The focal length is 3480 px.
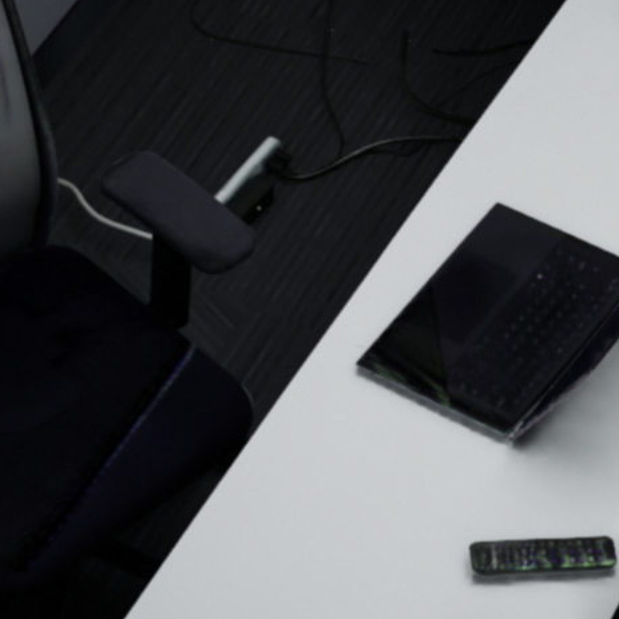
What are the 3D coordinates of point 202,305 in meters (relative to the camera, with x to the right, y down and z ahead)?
(-0.173, -0.006, 5.620)

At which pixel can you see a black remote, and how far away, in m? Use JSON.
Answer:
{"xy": [574, 548], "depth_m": 4.252}

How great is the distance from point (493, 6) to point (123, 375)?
4.745 feet

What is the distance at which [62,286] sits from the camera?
16.485ft

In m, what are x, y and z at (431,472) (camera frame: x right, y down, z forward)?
(0.152, 0.204, 4.364)

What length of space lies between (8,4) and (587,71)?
80.7cm

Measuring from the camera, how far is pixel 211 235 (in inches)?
191.15

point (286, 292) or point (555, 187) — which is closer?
point (555, 187)

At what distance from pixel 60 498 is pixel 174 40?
1471 millimetres

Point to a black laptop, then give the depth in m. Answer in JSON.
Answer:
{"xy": [534, 333], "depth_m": 4.498}

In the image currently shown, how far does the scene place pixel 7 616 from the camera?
5206 mm

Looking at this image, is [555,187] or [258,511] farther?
[555,187]

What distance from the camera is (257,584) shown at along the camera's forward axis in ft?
13.942

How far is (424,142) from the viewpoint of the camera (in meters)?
5.852

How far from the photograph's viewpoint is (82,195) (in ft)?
18.764

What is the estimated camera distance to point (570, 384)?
425.4 cm

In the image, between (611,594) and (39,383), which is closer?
(611,594)

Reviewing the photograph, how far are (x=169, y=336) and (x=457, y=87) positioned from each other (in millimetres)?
1160

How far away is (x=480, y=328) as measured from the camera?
4.507 meters
